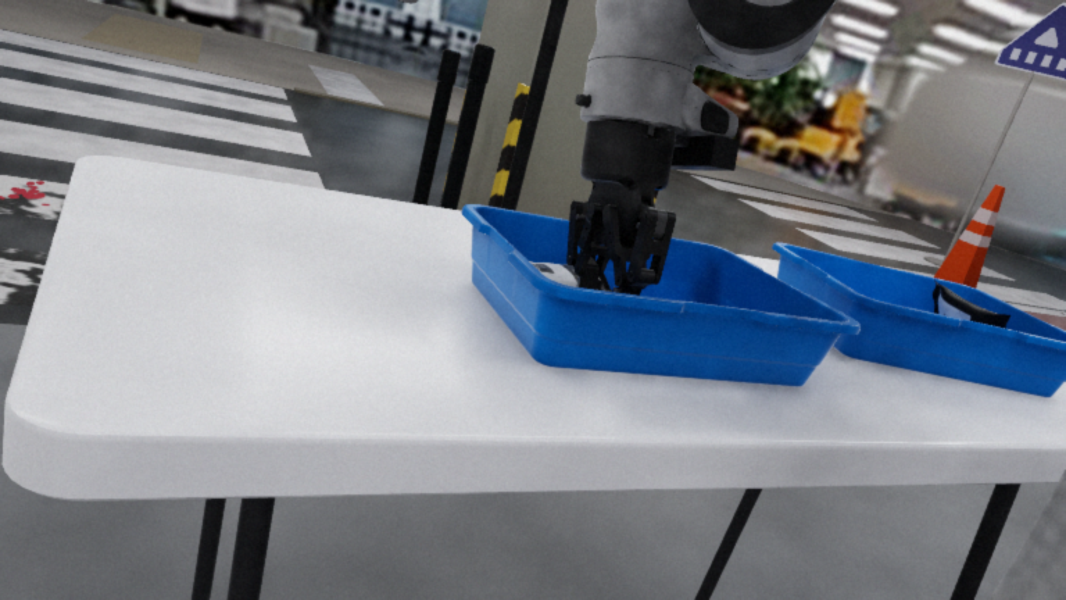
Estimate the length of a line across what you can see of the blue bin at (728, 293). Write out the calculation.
Real size ≈ 33.7 cm
Edge pixels: (471, 278), (836, 340)
Apparent size = sqrt((836 - 471)^2 + (340 - 278)^2) = 370 px
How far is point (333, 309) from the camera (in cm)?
60.7
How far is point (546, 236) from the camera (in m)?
0.79
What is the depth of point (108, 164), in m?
0.84
